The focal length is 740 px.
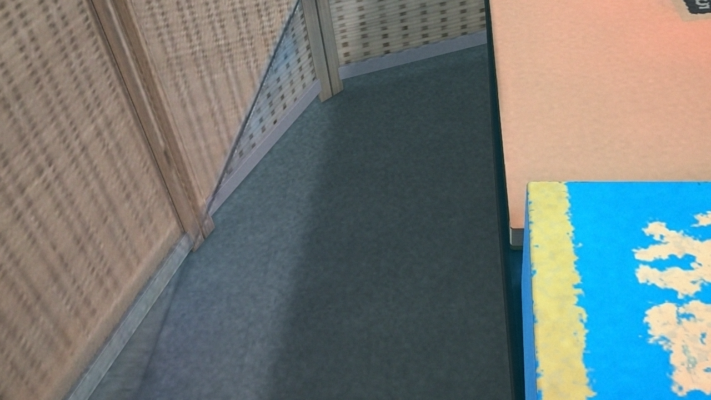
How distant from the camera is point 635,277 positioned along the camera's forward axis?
7.41 inches

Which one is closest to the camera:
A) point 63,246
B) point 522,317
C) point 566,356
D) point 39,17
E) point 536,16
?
point 566,356

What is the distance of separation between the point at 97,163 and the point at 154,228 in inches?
7.46

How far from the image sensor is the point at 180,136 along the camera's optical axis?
1.25 m

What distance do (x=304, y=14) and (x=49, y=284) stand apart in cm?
78.1

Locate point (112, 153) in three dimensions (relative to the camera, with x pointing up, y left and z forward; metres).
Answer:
(0.071, 0.367, 1.113)

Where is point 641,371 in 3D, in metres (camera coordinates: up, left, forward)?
(-0.039, -0.065, 0.168)

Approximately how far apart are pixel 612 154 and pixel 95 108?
0.93 meters

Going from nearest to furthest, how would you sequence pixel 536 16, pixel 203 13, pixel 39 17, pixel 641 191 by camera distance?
1. pixel 641 191
2. pixel 536 16
3. pixel 39 17
4. pixel 203 13

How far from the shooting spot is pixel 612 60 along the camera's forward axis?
12.81 inches

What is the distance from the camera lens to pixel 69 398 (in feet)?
3.54

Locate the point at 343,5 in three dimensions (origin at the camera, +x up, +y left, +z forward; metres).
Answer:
(0.416, 0.026, 1.575)

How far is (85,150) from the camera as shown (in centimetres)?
105.7

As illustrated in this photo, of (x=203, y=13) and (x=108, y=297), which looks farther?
(x=203, y=13)

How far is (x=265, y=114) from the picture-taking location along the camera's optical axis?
58.47 inches

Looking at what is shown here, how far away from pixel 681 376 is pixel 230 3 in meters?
1.24

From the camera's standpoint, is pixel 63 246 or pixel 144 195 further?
pixel 144 195

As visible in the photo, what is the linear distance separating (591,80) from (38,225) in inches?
33.74

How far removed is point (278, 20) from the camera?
1454mm

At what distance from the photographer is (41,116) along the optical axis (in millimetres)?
968

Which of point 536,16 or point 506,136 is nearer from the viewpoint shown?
point 506,136

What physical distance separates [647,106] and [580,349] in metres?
0.16

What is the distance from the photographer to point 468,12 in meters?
1.66
